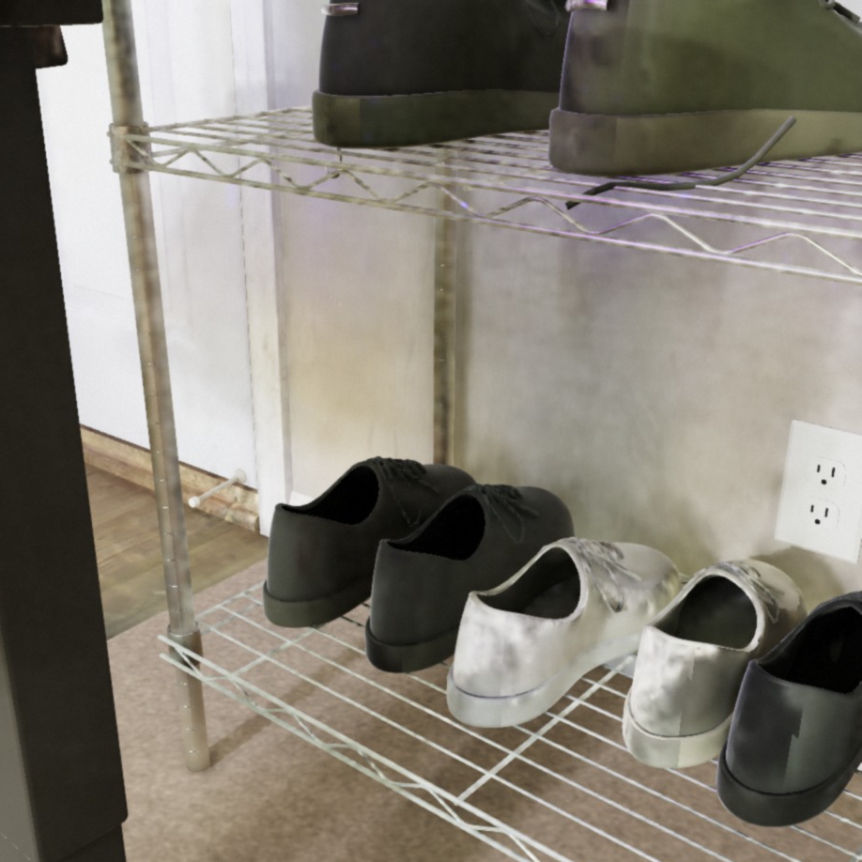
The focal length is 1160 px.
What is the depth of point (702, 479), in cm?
110.4
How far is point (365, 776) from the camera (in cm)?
108.0
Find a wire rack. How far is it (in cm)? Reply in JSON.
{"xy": [144, 248], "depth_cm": 87.9}
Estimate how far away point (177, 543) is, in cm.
98.6
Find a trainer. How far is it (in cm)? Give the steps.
Position in the image: (499, 641)
Endpoints: (518, 571), (585, 673)
Apparent size = sqrt((585 - 518)**2 + (673 - 571)**2) = 122 px
Physical size ~ 10.0 cm
Distance from the camera = focal length * physical size / apparent size = 1160 * 10.0 / 122 = 95.1 cm
